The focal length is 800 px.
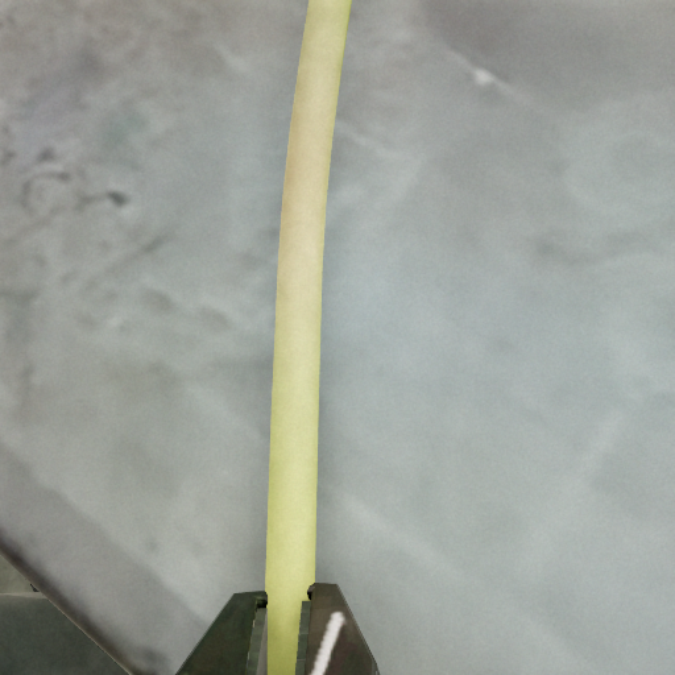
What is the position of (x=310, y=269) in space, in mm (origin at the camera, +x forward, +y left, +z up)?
(113, 4, 10)

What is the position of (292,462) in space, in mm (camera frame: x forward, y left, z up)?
(106, 6, -17)

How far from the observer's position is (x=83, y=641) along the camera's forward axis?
379 mm

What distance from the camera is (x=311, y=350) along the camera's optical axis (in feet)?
0.364

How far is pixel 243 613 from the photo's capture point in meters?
0.099

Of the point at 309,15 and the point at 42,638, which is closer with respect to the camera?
the point at 309,15

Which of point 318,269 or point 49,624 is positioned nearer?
point 318,269

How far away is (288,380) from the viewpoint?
0.109m

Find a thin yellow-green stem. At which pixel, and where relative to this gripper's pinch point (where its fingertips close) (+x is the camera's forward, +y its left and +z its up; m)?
[290,443], offset (-0.002, 0.000, 0.021)

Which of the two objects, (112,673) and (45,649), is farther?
(112,673)

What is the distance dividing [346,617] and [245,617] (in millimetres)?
13

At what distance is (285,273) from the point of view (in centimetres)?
11.3

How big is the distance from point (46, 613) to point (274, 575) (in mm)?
304

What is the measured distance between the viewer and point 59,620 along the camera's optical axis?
36.9 cm

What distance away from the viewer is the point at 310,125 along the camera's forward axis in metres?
0.117

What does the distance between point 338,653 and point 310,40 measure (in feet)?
0.282

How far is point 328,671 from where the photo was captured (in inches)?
3.35

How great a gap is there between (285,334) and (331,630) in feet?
0.130
